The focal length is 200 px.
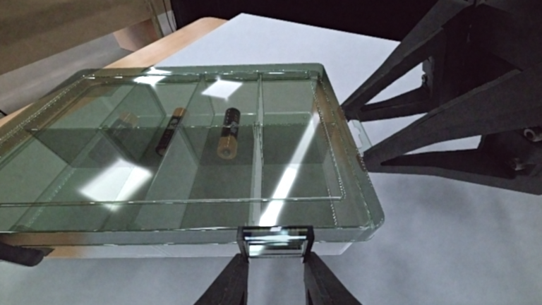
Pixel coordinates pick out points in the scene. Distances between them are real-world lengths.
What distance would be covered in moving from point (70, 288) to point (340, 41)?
1.460ft

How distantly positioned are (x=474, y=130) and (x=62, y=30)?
164.2 centimetres

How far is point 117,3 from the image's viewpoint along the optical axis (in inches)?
47.62

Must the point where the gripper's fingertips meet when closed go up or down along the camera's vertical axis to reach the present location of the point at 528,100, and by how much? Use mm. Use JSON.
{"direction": "up", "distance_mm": 68}

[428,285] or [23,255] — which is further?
[428,285]

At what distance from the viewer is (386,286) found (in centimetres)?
12.2

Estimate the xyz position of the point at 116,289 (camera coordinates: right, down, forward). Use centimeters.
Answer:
(-9.3, 8.2, 11.8)

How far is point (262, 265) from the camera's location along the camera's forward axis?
0.418 feet

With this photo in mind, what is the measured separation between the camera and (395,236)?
0.141 m

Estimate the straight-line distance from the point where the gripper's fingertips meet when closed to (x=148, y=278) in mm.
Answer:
89

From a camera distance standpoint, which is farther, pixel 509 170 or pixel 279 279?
pixel 279 279

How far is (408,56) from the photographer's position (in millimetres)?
110

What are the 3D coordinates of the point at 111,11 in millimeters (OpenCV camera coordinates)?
(-973, -861, 1197)

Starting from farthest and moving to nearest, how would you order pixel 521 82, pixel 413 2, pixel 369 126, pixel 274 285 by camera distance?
pixel 413 2
pixel 369 126
pixel 274 285
pixel 521 82

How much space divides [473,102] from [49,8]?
1.622m

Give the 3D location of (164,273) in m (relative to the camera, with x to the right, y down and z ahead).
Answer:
(-0.067, 0.076, 0.123)

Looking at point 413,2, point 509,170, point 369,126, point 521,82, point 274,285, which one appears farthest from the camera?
point 413,2

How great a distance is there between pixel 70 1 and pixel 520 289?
5.695 feet

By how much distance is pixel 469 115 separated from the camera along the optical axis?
7.6cm

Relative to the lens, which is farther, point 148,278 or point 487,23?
point 148,278

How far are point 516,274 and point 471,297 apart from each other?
0.039 m

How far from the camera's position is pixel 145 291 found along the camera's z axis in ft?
0.385

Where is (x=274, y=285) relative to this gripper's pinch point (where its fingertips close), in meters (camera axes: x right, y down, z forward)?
(0.000, 0.032, 0.032)

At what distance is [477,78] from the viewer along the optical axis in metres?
0.120

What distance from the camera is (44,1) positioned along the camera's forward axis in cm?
94.1

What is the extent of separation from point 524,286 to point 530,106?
0.454 ft

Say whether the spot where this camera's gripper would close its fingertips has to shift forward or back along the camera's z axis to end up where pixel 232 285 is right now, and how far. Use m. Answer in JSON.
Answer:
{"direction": "back", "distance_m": 0.026}
